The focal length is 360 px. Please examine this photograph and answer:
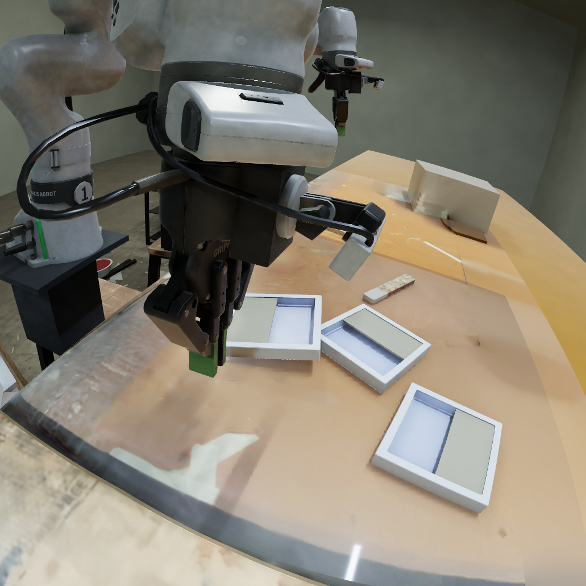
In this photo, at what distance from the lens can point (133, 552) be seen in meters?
0.190

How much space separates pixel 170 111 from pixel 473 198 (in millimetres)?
1151

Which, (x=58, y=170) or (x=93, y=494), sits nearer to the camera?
(x=93, y=494)

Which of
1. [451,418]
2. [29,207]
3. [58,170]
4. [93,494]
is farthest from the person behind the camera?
[58,170]

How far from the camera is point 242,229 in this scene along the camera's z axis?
0.686 ft

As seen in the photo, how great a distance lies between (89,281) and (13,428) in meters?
0.453

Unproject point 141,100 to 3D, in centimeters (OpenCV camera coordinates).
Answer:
(-10.3, -13.1, 20.8)

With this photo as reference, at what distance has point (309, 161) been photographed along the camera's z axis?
0.157 meters

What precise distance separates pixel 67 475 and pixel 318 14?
371 millimetres

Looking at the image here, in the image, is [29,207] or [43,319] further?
[43,319]

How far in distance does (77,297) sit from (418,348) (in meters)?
0.618

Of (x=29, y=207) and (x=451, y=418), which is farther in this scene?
(x=451, y=418)

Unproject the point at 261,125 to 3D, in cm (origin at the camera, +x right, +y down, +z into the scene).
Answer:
(-1.4, -6.9, 13.8)

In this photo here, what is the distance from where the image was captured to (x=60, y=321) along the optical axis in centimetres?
59.0

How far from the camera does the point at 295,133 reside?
0.477 feet

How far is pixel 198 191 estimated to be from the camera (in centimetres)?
19.4

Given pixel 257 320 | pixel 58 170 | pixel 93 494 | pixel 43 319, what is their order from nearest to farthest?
pixel 93 494 → pixel 257 320 → pixel 58 170 → pixel 43 319

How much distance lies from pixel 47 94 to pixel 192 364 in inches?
18.23

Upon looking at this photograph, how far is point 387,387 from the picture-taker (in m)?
0.402

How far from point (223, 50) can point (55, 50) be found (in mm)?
448

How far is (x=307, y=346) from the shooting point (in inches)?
15.79

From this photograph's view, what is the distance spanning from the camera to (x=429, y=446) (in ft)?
1.079

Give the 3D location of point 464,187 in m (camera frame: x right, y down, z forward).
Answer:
(0.562, -0.358, 1.074)
